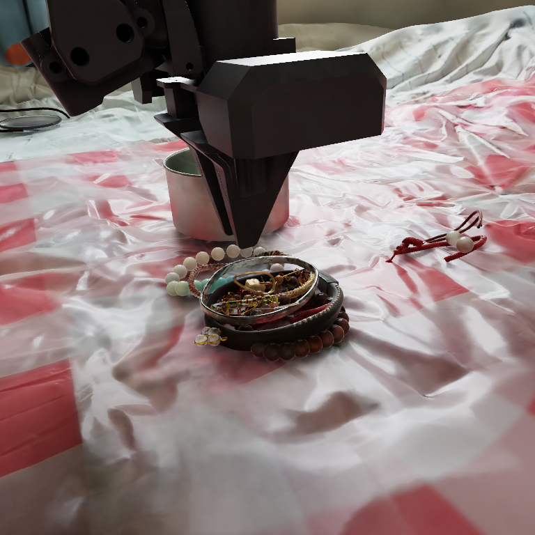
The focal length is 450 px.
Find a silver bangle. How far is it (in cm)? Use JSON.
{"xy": [230, 267], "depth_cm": 26.9}
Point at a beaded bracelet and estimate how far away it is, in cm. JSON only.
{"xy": [173, 290], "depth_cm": 26.8}
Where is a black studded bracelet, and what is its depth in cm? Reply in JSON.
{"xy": [300, 332], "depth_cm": 21.4}
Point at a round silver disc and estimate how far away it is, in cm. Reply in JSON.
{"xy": [42, 123], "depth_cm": 72.9}
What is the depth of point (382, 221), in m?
0.37
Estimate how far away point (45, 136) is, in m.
0.68
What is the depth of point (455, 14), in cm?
114.8
